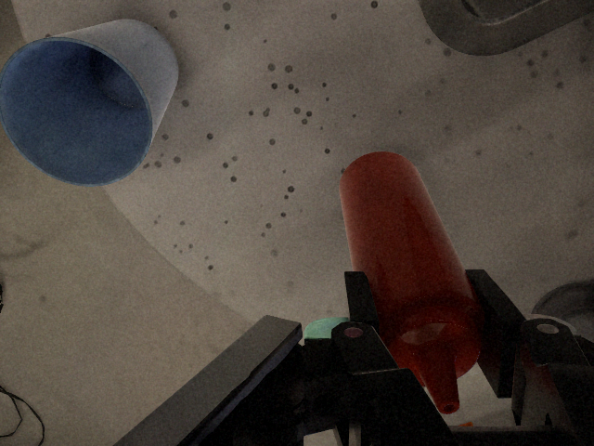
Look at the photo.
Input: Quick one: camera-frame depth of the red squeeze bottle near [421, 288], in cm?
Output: 14.1 centimetres
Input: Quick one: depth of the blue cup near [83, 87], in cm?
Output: 21.7 centimetres
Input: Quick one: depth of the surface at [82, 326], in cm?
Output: 103.6 centimetres
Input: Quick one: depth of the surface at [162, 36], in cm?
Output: 21.6 centimetres
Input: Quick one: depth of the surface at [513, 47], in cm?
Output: 21.9 centimetres
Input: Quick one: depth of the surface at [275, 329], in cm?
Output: 11.7 centimetres
